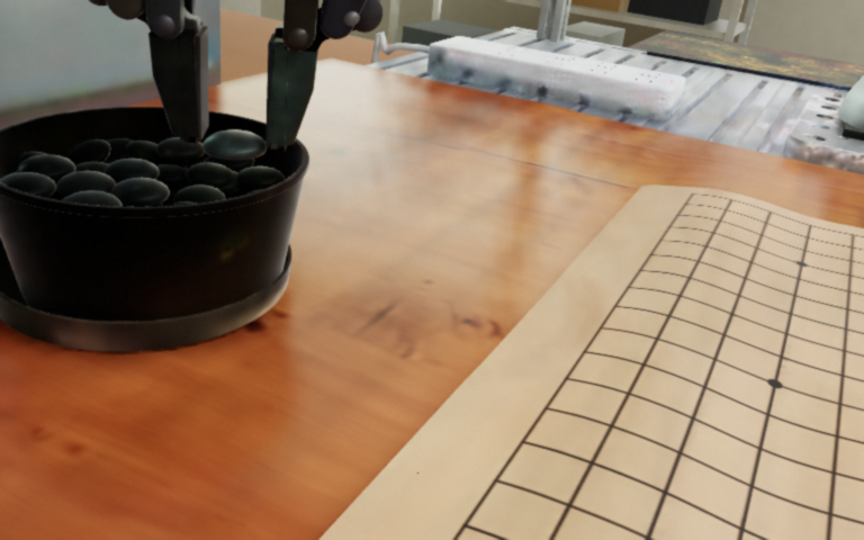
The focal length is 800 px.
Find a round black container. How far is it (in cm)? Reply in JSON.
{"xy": [206, 322], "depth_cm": 30.5}
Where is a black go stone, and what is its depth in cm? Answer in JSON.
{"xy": [225, 146], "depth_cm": 26.1}
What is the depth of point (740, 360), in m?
0.32
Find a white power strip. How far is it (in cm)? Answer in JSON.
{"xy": [442, 62], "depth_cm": 76.9}
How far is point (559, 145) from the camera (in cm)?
60.4
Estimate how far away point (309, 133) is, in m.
0.57
